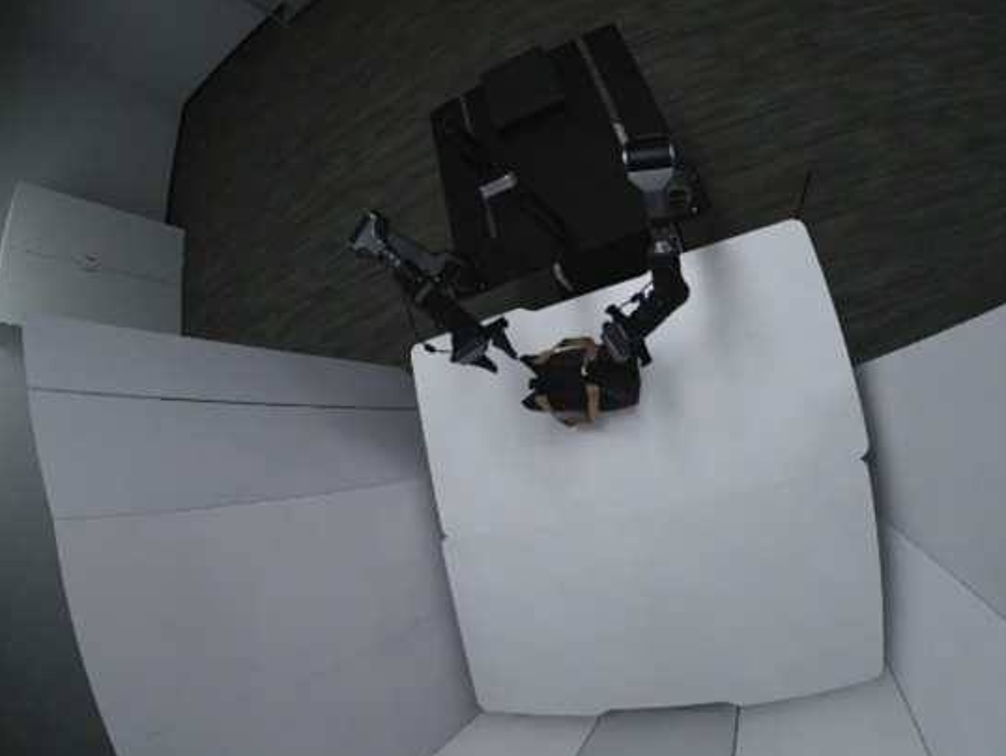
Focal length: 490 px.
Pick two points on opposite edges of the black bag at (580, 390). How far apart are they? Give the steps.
Real size ≈ 21.1 cm
Endpoints: (572, 339), (586, 422)
Apparent size = √((586 − 572)² + (422 − 339)²) = 84 px
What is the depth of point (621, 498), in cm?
116.8
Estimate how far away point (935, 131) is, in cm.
135.8
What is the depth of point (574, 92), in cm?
133.7
